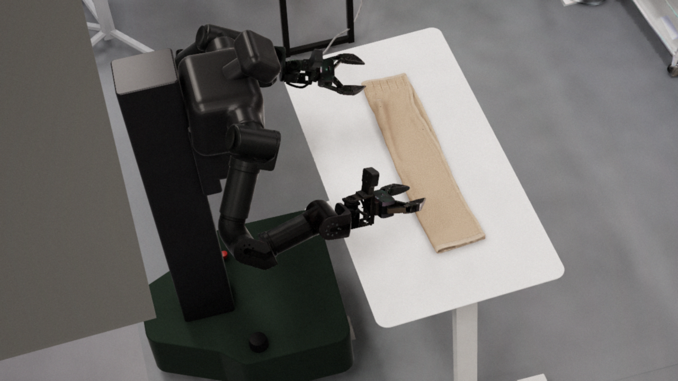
From where the camera is, is the surface at (288, 38) the more distant one compared to the surface at (337, 361)?

Yep

how far away is the tan towel at (424, 170) from the camera in this shot

Roughly 4.14 meters

Tell me if the surface at (432, 217) is nearer to the camera than 6 meters.

Yep

